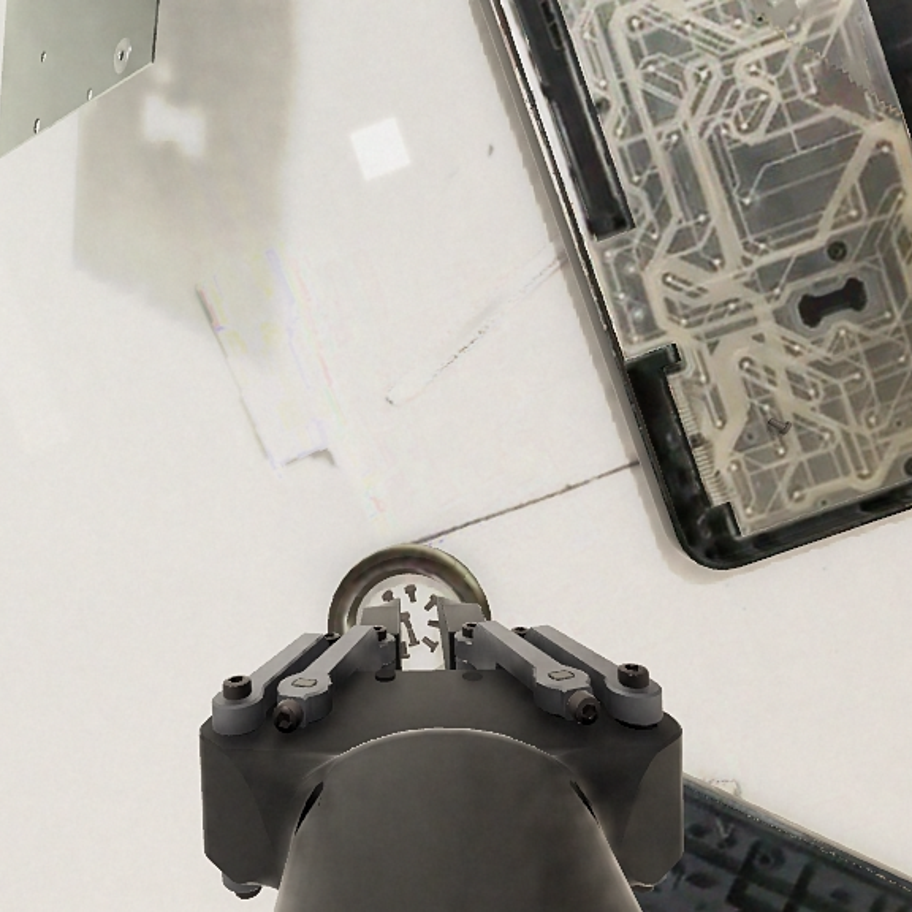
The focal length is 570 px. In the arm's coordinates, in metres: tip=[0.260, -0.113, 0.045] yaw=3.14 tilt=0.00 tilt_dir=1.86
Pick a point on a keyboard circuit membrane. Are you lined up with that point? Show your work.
Keyboard circuit membrane: pixel (851, 342)
Going straight down, the gripper lands at: (416, 579)
Error right in the picture ≈ 0.181 m
Error up in the picture ≈ 0.096 m
Picture right, in the arm's axes = (cos(yaw), sin(yaw)) = (cos(3.14), sin(3.14)) = (-1.000, 0.002)
Picture up, in the arm's axes = (-sin(yaw), cos(yaw)) = (-0.002, -1.000)
Move = error right · picture right + error up · picture up = 0.181 · (-1.000, 0.002) + 0.096 · (-0.002, -1.000) = (-0.181, -0.096) m
New position = tip + move = (0.260, -0.113) + (-0.181, -0.096) = (0.079, -0.209) m
Distance to move = √((-0.181)² + (-0.096)²) = 0.205 m
Lined up (within 0.02 m)? 0.205 ≥ 0.02, so no
